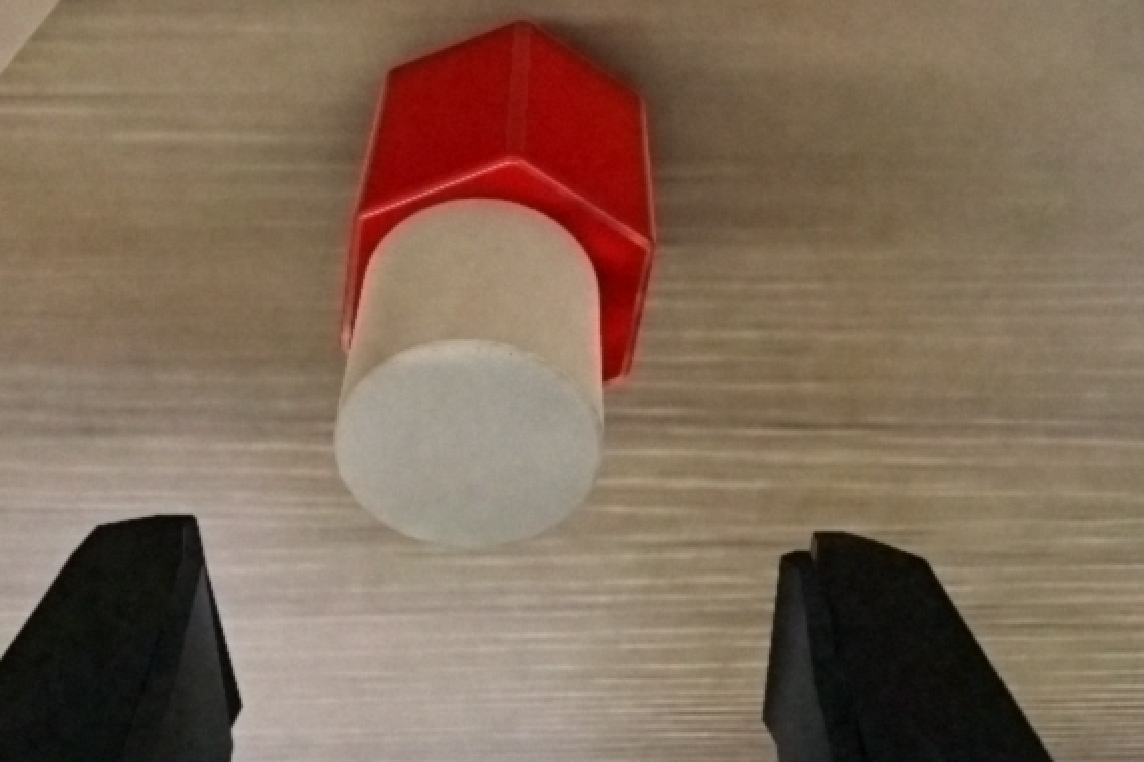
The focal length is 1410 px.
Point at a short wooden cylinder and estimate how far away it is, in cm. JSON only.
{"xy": [464, 359], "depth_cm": 14.5}
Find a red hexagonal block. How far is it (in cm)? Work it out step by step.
Location: (498, 87)
Edges: (361, 179), (653, 214)
Span in pixels = sqrt((653 - 361)**2 + (214 - 179)**2) = 294 px
Real span ~ 3.7 cm
Depth = focal length * real span / span in pixels = 1410 * 3.7 / 294 = 17.7 cm
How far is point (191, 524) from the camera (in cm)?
12.4
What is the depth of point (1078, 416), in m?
0.237
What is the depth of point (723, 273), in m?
0.223
